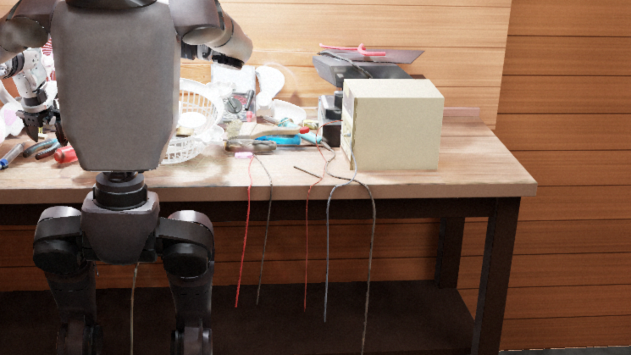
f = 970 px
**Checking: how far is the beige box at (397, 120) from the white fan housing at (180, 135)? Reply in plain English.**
My estimate is 0.45 m.

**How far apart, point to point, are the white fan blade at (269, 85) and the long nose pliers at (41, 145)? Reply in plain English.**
Somewhere around 0.55 m.

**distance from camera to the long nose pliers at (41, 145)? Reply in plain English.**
It's roughly 2.05 m from the lens.

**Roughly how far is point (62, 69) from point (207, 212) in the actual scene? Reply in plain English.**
It comes to 0.50 m.

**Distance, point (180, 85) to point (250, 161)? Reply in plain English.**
Approximately 0.24 m.

